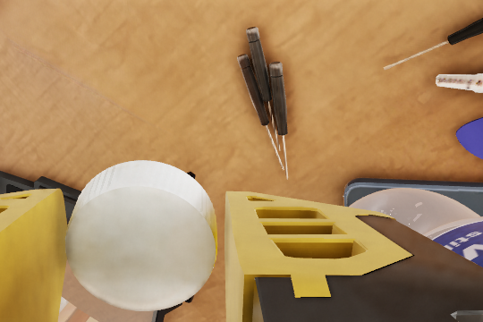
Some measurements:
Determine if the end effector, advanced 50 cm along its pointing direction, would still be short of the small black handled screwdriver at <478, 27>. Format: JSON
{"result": false}
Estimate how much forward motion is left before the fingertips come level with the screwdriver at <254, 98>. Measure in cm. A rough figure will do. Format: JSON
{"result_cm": 25}
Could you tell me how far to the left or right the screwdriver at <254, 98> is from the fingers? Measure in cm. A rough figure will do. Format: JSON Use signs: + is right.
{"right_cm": 5}
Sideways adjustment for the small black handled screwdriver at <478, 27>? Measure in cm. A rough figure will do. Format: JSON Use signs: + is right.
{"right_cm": 16}
